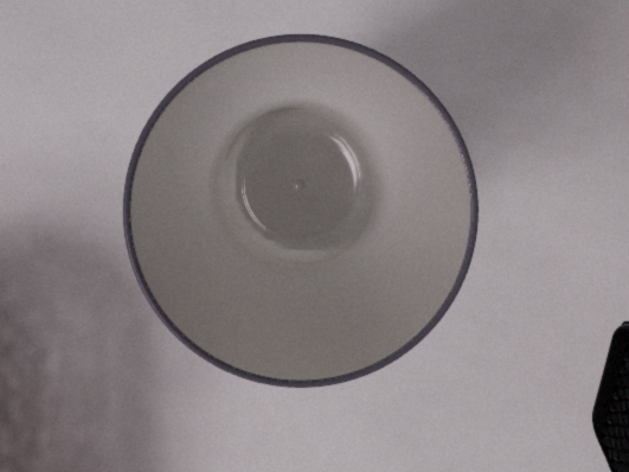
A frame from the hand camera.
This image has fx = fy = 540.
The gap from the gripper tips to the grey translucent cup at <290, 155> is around 5 inches.
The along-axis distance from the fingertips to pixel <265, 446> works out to 4 inches.
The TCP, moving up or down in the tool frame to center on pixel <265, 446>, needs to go 4 inches down.
